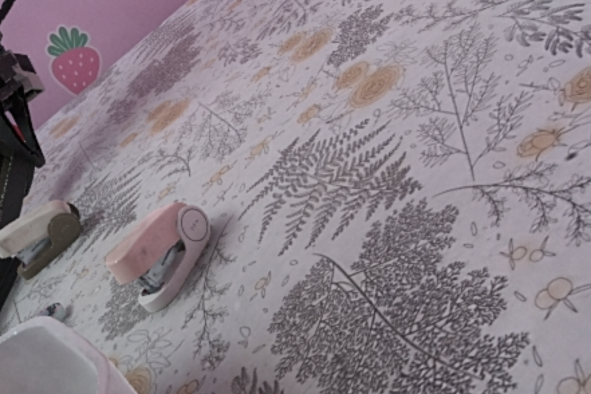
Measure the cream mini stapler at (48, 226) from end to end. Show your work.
Real span ≈ 5.8 cm
Edge pixels: (16, 254), (73, 205)
Apparent span = √((73 − 16)² + (254 − 205)²) = 75 px
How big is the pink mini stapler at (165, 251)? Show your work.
Real span ≈ 5.8 cm
Edge pixels: (136, 281), (205, 213)
Apparent span = √((205 − 136)² + (281 − 213)²) = 97 px
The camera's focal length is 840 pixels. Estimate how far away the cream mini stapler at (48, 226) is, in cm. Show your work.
Distance from the camera = focal length × real span ÷ apparent span = 840 × 5.8 ÷ 75 = 65.0 cm
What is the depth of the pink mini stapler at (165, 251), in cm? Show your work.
Distance from the camera = focal length × real span ÷ apparent span = 840 × 5.8 ÷ 97 = 50.2 cm
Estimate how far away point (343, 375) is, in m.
0.34
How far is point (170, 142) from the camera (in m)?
0.71
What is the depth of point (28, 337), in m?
0.41
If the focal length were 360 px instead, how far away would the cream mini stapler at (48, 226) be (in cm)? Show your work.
Distance from the camera = focal length × real span ÷ apparent span = 360 × 5.8 ÷ 75 = 27.8 cm
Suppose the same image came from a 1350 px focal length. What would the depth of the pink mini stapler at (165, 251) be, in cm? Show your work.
Distance from the camera = focal length × real span ÷ apparent span = 1350 × 5.8 ÷ 97 = 80.7 cm
